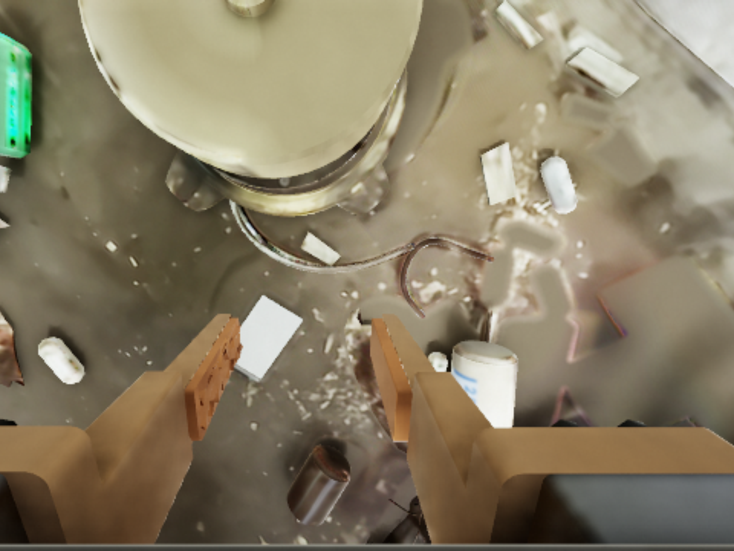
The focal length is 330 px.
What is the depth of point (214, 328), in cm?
8.8
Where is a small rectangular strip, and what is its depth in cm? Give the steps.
Location: (517, 31)
Edges: (497, 7), (535, 45)
Apparent span = √((535 - 497)² + (45 - 7)²) = 54 px
True span ≈ 2.4 cm
Depth = focal length × true span / apparent span = 330 × 2.4 / 54 = 14.7 cm
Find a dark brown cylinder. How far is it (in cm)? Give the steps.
Location: (312, 498)
Edges: (298, 472), (337, 497)
Apparent span = √((337 - 298)² + (497 - 472)²) = 46 px
True span ≈ 2.3 cm
Depth = focal length × true span / apparent span = 330 × 2.3 / 46 = 16.5 cm
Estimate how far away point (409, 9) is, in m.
0.099
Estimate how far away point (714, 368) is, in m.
0.178
